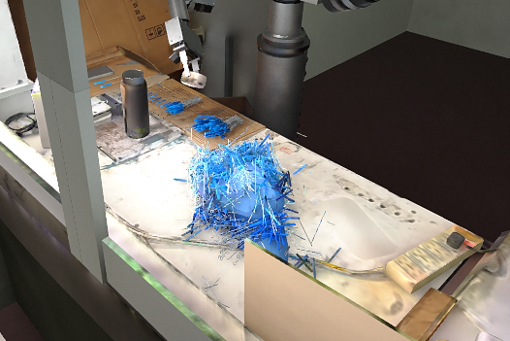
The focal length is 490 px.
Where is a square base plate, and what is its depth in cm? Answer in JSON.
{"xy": [116, 147], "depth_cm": 140.3}
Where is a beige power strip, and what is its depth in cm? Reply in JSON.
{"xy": [410, 272], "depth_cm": 98.4}
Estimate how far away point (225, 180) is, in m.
1.093
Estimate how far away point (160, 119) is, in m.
1.530
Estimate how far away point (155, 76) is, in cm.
179.2
